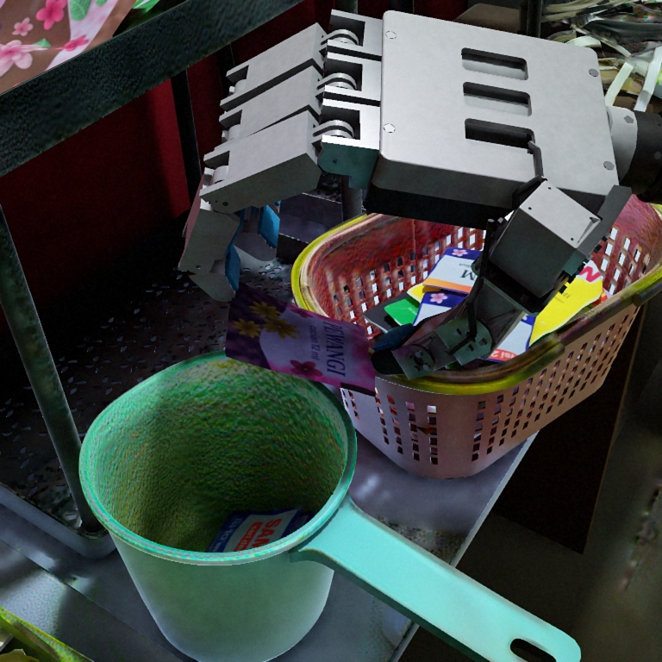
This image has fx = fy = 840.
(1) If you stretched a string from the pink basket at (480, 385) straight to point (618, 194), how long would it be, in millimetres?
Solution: 155 millimeters
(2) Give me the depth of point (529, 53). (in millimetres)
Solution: 421 millimeters
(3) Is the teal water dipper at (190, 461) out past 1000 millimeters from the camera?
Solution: no
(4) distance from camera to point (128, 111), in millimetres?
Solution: 751 millimeters
